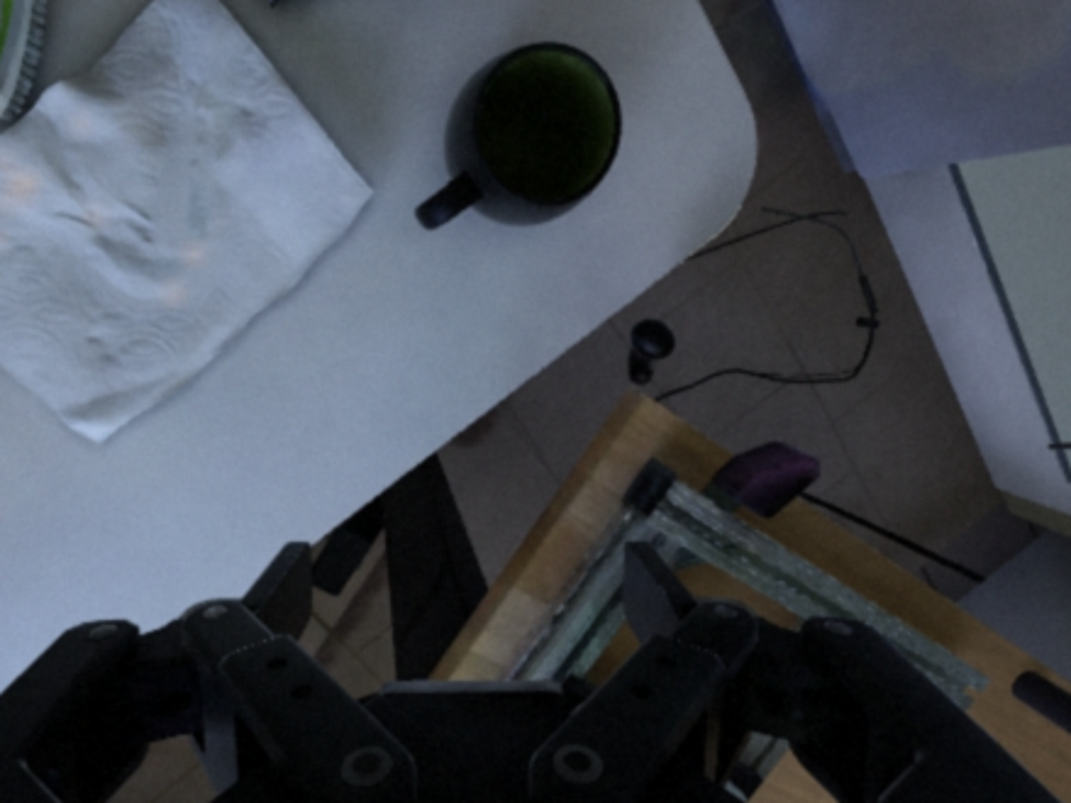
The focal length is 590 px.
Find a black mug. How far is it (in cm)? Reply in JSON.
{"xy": [511, 167], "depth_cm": 44.0}
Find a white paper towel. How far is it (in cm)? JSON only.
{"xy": [154, 211], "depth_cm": 41.1}
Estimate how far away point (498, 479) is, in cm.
131.8
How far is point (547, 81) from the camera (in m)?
0.401
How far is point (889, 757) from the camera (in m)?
0.087
